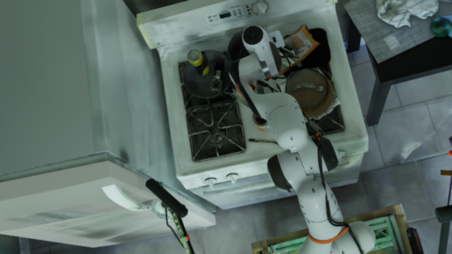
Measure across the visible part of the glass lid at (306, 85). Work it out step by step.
True size ≈ 16.5 cm
Endpoints: (293, 73), (323, 102)
Apparent size = √((323 - 293)² + (102 - 73)²) = 42 px
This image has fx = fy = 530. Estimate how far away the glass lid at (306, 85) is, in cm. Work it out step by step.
Distance = focal length · true size / apparent size = 530 · 16.5 / 42 = 208.2 cm
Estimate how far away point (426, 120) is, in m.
2.884
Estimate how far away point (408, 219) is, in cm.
276.8
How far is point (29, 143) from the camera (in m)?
1.575
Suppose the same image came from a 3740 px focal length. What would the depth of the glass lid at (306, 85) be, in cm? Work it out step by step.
Distance = focal length · true size / apparent size = 3740 · 16.5 / 42 = 1469.3 cm
